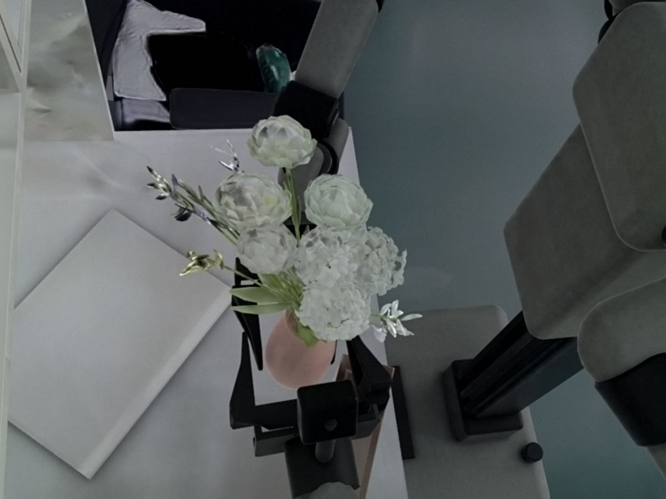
> How far does the camera sit from the white cloth at (132,58)? (in inches) Round it.
About 60 inches
> How far off is the white rectangular slab at (106,355) from whoever took this picture? (in inches) Round it.
About 38 inches
> Pixel (303,365): less than 10 inches from camera?
No
> Camera distance of pixel (95,246)? (in inches) Round it.
About 40 inches
> depth from camera for pixel (471,440)
(in inches) Round it.
About 61 inches
> What depth does the camera see pixel (228,50) at? (in inches) Round it.
About 61 inches
> What's the depth of pixel (98,291) in this frame? (in inches) Round it.
About 39 inches
